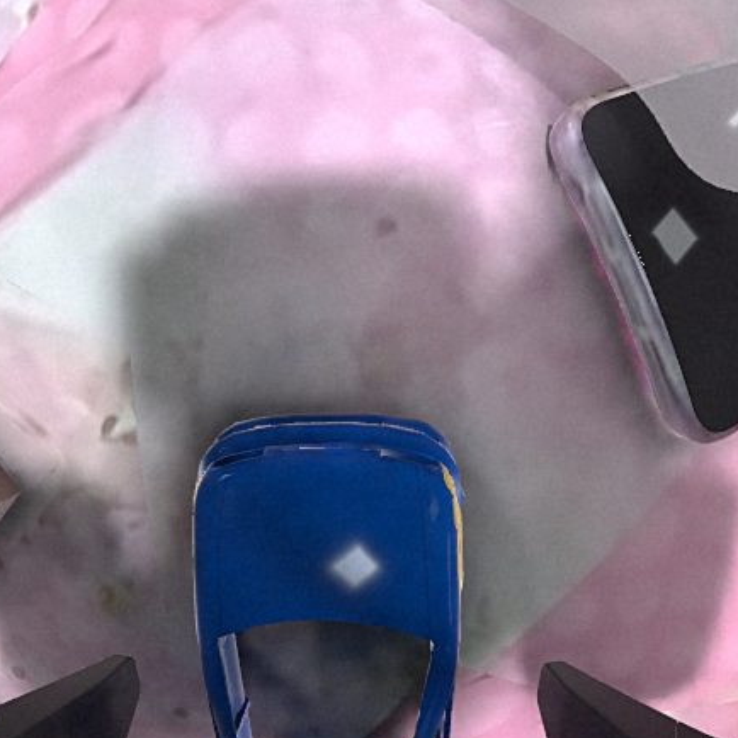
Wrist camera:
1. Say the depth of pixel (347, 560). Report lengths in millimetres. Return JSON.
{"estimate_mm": 82}
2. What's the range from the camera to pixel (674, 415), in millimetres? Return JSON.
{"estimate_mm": 95}
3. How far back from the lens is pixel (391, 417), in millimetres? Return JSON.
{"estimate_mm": 102}
